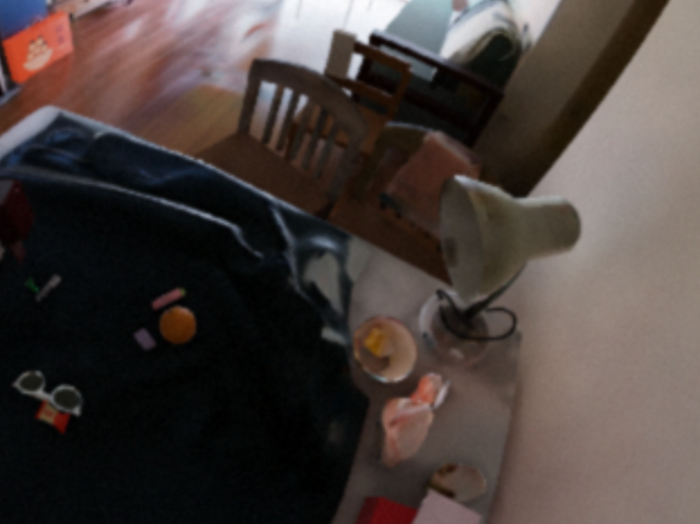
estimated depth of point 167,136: 1718 mm
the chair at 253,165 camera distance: 1144 mm
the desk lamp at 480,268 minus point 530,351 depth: -295 mm
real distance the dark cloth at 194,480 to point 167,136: 1702 mm
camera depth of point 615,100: 733 mm
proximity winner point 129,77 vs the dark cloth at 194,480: the dark cloth at 194,480
